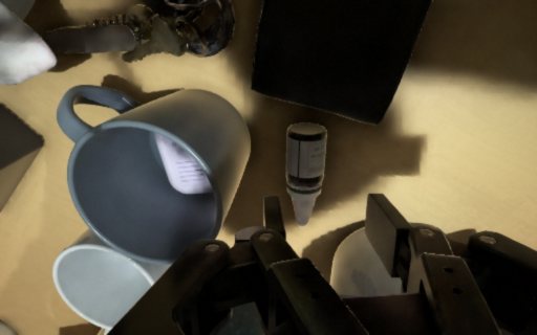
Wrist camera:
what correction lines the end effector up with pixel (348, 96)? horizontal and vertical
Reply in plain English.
Go 0.9 inches to the right and 1.9 inches up.

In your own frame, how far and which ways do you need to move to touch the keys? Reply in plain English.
Estimate: 4.2 inches to the left, 3.6 inches up and 4.0 inches forward.

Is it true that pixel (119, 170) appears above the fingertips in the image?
Yes.

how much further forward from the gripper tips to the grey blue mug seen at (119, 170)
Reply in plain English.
2.7 inches from the fingertips.

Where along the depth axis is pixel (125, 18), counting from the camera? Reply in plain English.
Pixel (125, 18) sits about 9.3 inches away.

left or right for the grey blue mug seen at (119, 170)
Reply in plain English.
It's left for the grey blue mug seen at (119, 170).

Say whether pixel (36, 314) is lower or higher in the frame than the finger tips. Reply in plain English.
Pixel (36, 314) is lower in the frame.

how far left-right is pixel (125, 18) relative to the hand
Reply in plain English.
Roughly 4.5 inches to the left for pixel (125, 18).

